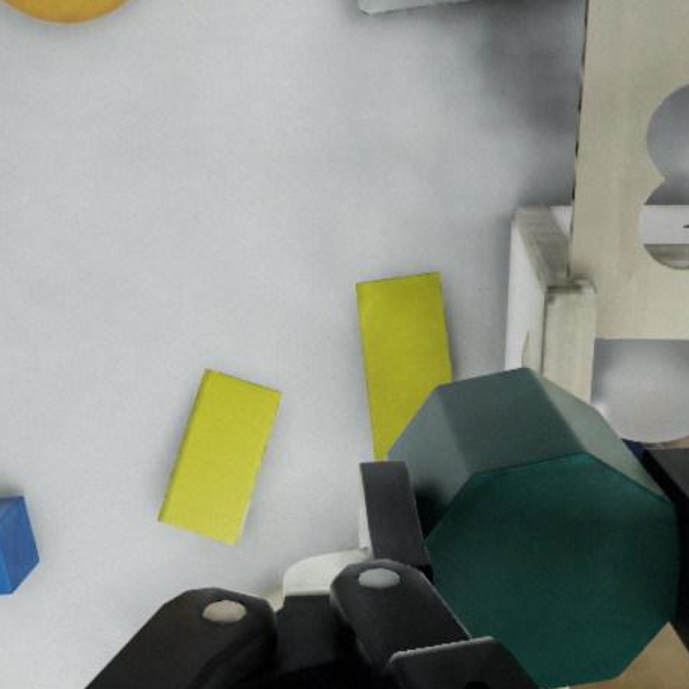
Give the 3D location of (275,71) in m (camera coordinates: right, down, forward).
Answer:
(-0.024, -0.092, 0.368)

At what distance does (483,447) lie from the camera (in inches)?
6.18

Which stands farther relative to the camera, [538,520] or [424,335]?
[424,335]

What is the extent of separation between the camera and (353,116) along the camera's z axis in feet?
1.211

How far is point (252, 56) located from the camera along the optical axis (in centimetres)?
36.7

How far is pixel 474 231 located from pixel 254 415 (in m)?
0.103

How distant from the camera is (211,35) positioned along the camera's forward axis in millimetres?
367

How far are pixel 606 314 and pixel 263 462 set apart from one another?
0.619 ft

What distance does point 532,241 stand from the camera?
0.296 meters

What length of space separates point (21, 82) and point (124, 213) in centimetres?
5.7

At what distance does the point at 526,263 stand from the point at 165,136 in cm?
14.9

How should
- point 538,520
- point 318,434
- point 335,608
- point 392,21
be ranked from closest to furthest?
point 335,608 → point 538,520 → point 392,21 → point 318,434

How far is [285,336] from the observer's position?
391 mm

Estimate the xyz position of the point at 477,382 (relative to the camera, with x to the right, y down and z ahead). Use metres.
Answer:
(0.022, 0.007, 0.183)

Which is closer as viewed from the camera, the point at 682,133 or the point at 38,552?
the point at 682,133

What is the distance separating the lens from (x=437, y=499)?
155 millimetres

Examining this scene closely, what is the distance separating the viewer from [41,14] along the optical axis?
1.183ft

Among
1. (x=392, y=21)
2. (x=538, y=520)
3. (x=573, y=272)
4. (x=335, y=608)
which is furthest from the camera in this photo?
(x=392, y=21)

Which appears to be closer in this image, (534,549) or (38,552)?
(534,549)

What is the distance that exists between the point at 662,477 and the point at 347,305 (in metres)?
0.232

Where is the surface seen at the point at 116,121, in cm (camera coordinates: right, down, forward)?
(-8.0, -7.9, 37.7)

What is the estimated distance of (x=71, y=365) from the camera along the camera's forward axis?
0.401 m

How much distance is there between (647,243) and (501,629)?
0.534 feet
